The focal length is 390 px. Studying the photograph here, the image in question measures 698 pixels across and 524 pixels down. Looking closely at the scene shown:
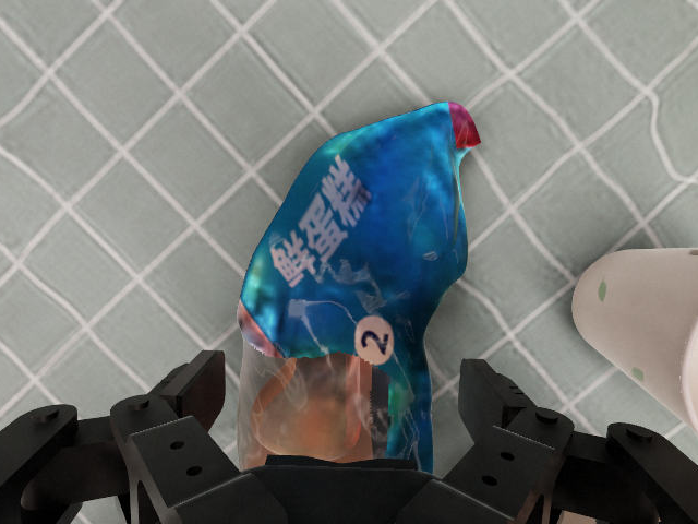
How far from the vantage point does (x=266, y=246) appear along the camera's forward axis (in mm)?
147

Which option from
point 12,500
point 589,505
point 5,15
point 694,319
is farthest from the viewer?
point 5,15

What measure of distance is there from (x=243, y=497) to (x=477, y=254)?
0.510 feet

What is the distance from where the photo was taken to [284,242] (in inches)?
5.73

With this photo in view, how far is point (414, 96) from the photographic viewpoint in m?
0.178

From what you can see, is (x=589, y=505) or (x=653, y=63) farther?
(x=653, y=63)

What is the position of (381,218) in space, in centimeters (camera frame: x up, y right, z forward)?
(1.6, 1.2, 14.6)

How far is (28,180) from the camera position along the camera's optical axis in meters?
0.181

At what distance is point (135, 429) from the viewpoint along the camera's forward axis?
8.6 cm

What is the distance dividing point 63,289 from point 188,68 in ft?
0.399

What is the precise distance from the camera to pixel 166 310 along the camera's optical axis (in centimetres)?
19.1

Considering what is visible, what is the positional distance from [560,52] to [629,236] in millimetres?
90

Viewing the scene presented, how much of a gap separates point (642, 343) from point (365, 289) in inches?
3.78

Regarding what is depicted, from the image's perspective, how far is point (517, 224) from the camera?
7.32 inches

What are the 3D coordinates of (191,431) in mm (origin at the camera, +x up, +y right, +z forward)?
(-34, -31, 77)

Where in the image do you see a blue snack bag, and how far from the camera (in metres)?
(362, 265), 0.142 metres

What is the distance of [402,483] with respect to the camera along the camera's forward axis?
74 millimetres

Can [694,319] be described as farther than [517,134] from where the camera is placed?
No
